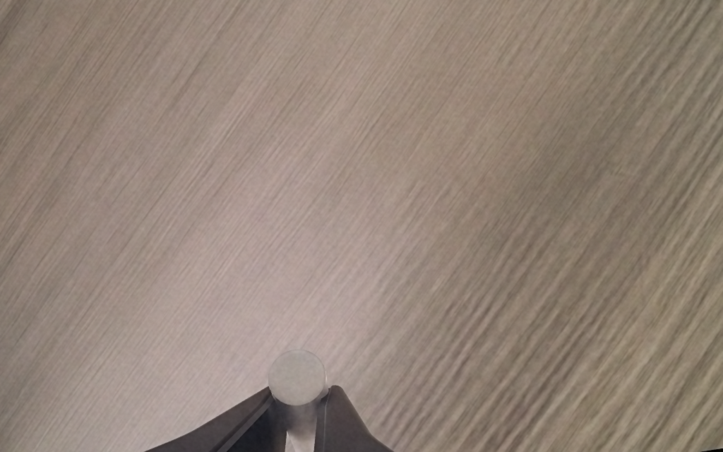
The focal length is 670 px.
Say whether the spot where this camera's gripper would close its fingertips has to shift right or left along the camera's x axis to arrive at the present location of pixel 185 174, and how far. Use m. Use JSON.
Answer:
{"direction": "left", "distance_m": 0.042}

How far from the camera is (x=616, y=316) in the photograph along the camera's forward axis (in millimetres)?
190

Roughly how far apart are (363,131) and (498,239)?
50 mm

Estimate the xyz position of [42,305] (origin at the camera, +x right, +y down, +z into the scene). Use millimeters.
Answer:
(-95, 24, 200)

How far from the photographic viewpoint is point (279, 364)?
10.4 centimetres

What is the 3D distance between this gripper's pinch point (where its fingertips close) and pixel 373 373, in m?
0.077

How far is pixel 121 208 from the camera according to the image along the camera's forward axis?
0.200 m

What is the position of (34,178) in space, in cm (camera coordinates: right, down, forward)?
(-9.8, -1.4, 20.2)

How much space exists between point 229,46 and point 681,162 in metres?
0.136

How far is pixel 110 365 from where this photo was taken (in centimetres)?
19.8

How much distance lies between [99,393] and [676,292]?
0.170 meters

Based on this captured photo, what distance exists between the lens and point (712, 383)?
0.188 metres

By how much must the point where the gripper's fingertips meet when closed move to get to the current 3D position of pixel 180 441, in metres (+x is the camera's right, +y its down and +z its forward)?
(-0.010, -0.008, -0.044)

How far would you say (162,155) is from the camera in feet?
0.655

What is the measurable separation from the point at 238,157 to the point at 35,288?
2.86 inches

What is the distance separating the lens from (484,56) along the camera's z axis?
0.195 m

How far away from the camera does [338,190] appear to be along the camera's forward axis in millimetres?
196

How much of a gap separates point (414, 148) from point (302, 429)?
103 millimetres

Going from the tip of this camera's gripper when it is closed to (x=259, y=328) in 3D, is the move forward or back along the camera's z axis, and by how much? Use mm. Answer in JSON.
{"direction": "forward", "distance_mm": 77}

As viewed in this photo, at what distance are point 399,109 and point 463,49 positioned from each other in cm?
2.5

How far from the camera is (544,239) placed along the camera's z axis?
0.192 metres

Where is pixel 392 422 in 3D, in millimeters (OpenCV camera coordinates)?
(9, 57, 193)
